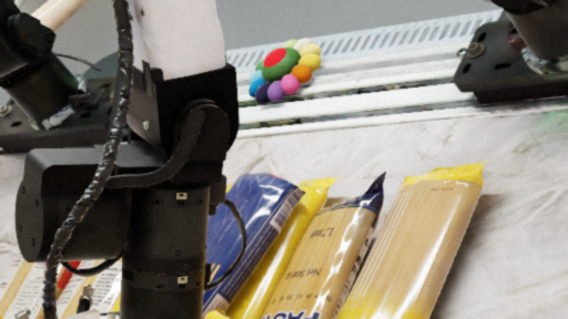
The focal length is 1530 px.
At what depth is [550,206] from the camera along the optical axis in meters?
1.084

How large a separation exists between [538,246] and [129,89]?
1.023 ft

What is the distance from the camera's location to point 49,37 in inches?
59.84

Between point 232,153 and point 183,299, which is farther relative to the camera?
point 232,153

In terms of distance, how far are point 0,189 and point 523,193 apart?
2.149ft

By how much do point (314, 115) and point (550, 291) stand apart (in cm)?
37.2

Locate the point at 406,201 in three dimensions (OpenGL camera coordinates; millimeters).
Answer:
(91, -31, -1136)

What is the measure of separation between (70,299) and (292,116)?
25.3cm

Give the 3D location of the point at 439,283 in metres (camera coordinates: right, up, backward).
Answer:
(0.109, -0.087, -1.069)

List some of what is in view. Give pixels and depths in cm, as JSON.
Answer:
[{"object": "yellow spaghetti bag", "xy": [428, 216], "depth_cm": 110.6}, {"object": "pasta bag", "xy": [302, 287], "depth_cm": 112.6}, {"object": "rainbow flower toy", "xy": [272, 78], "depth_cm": 138.7}]

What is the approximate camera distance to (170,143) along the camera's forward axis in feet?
3.247

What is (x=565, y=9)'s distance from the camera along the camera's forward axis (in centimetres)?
110.9

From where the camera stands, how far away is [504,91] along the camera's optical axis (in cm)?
119.7

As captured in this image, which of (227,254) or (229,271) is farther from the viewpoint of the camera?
(227,254)

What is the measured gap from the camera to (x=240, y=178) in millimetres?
1230

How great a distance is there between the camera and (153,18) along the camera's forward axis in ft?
3.177

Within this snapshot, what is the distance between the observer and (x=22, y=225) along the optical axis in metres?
1.007

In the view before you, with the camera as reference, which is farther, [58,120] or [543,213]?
[58,120]
